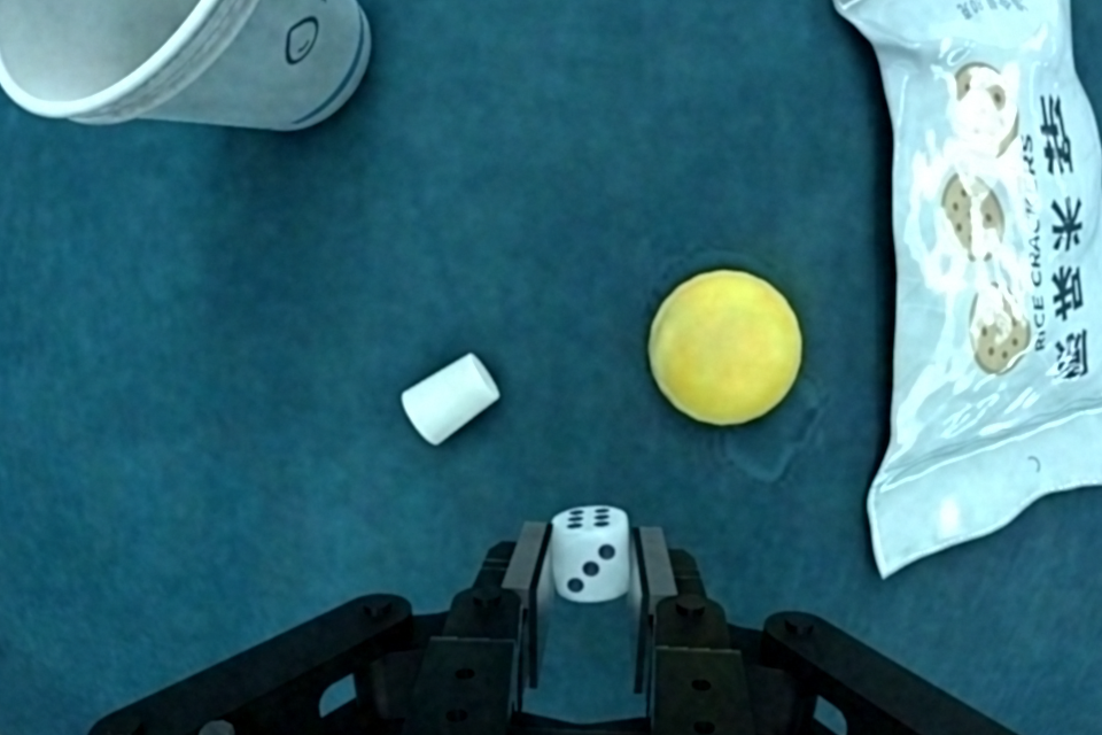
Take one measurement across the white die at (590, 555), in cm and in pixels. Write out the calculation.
Physical span ~ 2.2 cm
Edge pixels: (587, 507), (593, 601)
Span in the image = sqrt((593 - 587)**2 + (601 - 507)**2) = 94 px
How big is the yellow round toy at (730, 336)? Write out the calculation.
Physical span ~ 4.6 cm
Edge pixels: (691, 416), (759, 279)
Span in the image = sqrt((759 - 691)**2 + (416 - 279)**2) = 153 px
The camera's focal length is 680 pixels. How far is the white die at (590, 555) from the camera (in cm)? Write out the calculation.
Distance from the camera = focal length * physical span / span in the image = 680 * 2.2 / 94 = 15.9 cm
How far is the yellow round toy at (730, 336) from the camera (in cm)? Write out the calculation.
Distance from the camera = focal length * physical span / span in the image = 680 * 4.6 / 153 = 20.4 cm
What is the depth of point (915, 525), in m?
0.22
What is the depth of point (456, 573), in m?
0.23
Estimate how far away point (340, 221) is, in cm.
19.7
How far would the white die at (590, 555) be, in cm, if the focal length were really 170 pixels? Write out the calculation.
Distance from the camera = focal length * physical span / span in the image = 170 * 2.2 / 94 = 4.0 cm
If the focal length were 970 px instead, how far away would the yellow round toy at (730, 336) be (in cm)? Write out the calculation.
Distance from the camera = focal length * physical span / span in the image = 970 * 4.6 / 153 = 29.2 cm
